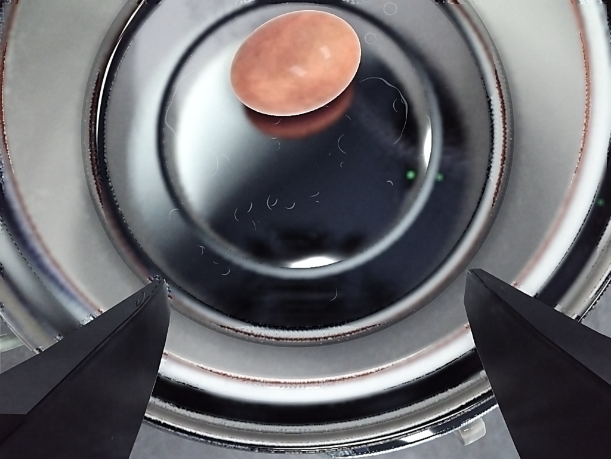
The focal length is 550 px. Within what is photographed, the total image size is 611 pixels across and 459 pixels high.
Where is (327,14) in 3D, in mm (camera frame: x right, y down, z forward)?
(9, -90, 231)

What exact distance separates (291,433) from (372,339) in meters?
0.072

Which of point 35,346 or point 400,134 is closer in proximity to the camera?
point 35,346

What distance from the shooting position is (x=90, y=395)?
96mm

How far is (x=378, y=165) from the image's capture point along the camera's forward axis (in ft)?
0.847

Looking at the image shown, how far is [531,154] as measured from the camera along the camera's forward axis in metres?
0.230

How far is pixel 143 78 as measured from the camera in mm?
263

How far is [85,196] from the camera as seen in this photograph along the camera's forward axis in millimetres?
243

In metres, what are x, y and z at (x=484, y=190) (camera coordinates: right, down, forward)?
(0.083, -0.018, 0.258)

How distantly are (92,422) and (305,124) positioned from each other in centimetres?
18.6

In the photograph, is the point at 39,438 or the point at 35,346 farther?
the point at 35,346

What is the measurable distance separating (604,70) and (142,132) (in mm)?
192

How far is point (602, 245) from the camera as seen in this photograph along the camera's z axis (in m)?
0.176

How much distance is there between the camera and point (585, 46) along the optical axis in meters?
0.187

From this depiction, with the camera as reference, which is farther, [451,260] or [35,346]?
[451,260]

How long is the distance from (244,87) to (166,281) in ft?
0.312

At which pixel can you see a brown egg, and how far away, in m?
(312,70), 0.223 m

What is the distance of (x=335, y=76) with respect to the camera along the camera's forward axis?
0.229 metres
